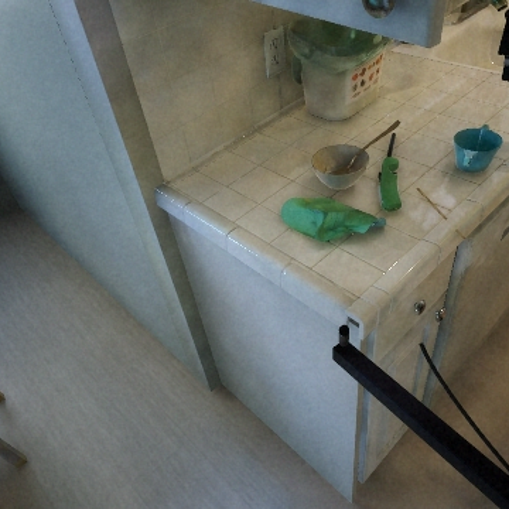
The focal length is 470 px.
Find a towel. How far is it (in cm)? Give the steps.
Location: (321, 212)
Opposite edges: (282, 219), (385, 219)
Apparent size = 385 − 282 = 103 px
Physical size ≈ 21.0 cm
Distance = focal length × physical size / apparent size = 470 × 21.0 / 103 = 95.8 cm
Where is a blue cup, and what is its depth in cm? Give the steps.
Location: (475, 147)
Opposite edges: (454, 148), (500, 148)
Apparent size = 500 − 454 = 46 px
Physical size ≈ 10.1 cm
Distance = focal length × physical size / apparent size = 470 × 10.1 / 46 = 103.2 cm
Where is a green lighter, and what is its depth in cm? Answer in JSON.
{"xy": [386, 177], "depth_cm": 103.8}
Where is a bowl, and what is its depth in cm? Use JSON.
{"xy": [340, 159], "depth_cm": 109.5}
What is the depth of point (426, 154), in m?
1.117
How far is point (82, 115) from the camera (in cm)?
114.7
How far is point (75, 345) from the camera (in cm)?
201.8
